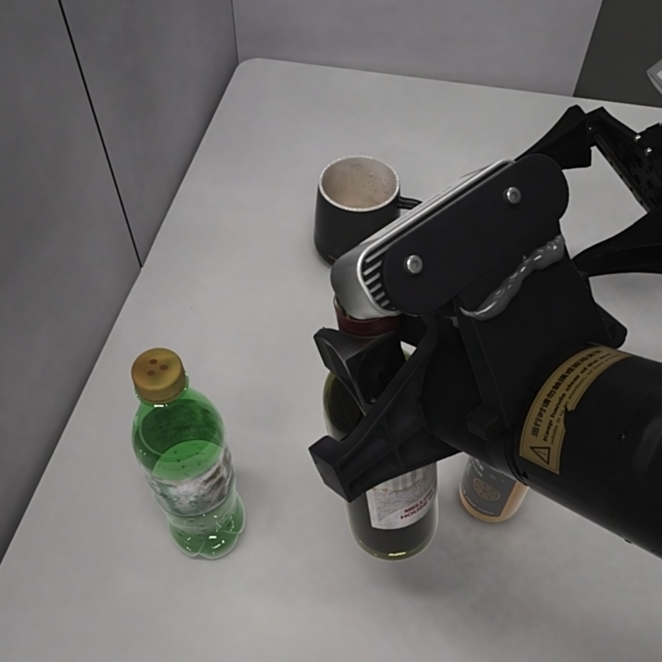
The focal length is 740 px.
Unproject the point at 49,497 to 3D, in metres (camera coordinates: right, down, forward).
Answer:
(-0.245, 0.145, 0.647)

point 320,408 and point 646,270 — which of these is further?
point 320,408

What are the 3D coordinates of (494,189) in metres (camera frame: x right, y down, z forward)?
(0.053, -0.046, 0.242)

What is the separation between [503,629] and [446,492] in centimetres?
12.0

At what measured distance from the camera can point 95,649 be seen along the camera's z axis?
572 mm

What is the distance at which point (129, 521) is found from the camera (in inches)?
24.94

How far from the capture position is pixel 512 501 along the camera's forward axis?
1.958ft

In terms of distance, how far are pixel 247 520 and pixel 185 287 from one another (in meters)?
0.272

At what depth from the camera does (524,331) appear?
0.812ft

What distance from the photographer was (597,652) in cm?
57.3

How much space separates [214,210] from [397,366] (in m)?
0.589

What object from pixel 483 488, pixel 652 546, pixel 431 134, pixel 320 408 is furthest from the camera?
pixel 431 134

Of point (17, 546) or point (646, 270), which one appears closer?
point (646, 270)

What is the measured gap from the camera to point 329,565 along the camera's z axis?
61.2 cm

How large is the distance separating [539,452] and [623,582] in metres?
0.433

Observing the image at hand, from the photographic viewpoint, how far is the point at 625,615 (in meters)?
0.589

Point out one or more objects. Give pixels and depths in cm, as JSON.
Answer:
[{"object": "green soda bottle", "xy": [198, 479], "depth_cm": 49.1}]

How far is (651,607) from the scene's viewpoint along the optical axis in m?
0.593
